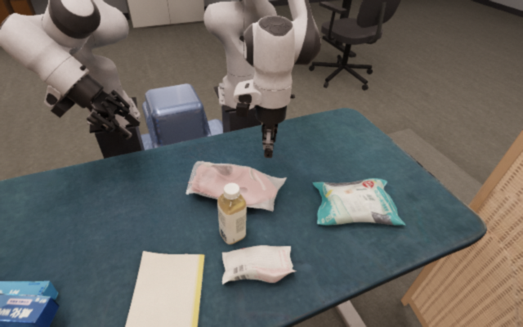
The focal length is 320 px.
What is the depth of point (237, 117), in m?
1.305
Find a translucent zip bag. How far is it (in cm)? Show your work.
Position in the image: (252, 188)
Endpoints: (191, 175), (276, 192)
Apparent size = √((276 − 191)² + (192 − 175)²) = 87 px
Physical size ≈ 24.1 cm
Distance from the camera = focal length × physical size / apparent size = 320 × 24.1 / 87 = 88.6 cm
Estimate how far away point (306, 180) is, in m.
1.006
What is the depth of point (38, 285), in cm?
66.5
